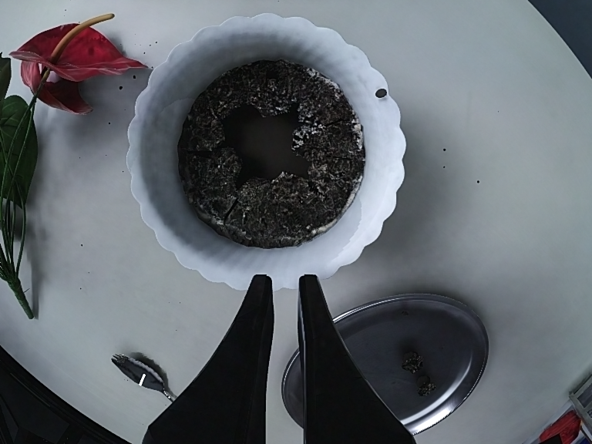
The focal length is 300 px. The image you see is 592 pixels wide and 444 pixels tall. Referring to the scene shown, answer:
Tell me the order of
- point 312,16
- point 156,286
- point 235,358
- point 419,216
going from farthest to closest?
point 156,286
point 419,216
point 312,16
point 235,358

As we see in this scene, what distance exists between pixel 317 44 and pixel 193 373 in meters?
0.291

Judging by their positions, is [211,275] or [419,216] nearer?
[211,275]

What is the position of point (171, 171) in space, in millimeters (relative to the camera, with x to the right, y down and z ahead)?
(-66, -27, 149)

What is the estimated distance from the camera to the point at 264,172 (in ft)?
0.552

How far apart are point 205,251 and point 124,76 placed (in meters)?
0.162

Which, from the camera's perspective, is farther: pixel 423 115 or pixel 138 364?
pixel 138 364

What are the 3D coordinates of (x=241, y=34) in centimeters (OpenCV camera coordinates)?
(-2.3, -8.1, 11.2)

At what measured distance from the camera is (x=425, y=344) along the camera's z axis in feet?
0.801

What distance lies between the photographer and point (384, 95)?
0.374 feet

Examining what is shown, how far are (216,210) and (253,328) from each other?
0.085 m

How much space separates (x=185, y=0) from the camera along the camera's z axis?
174mm

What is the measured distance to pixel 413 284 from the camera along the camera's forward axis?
0.231 m

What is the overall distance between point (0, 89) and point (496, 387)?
55.4cm

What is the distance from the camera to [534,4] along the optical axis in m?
0.377

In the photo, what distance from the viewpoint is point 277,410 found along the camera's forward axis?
0.896ft

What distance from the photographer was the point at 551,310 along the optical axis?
9.45 inches
